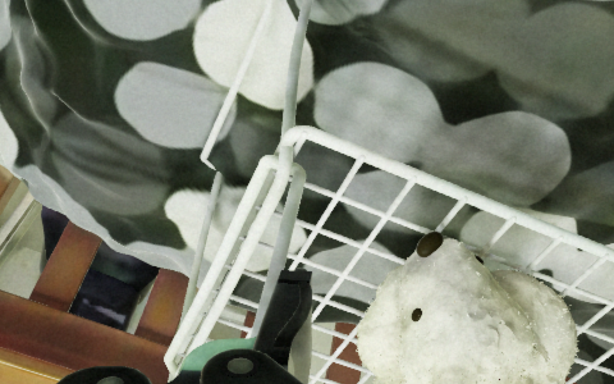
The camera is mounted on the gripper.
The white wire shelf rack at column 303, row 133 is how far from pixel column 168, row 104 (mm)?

Around 274 mm.

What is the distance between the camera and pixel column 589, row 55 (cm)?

Around 43.2 cm.

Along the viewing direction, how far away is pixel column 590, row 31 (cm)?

Around 42.2 cm.

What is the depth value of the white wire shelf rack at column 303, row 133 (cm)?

Around 32.0 cm.

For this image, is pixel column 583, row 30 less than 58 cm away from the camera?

Yes.

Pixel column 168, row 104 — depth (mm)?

Around 569 mm.

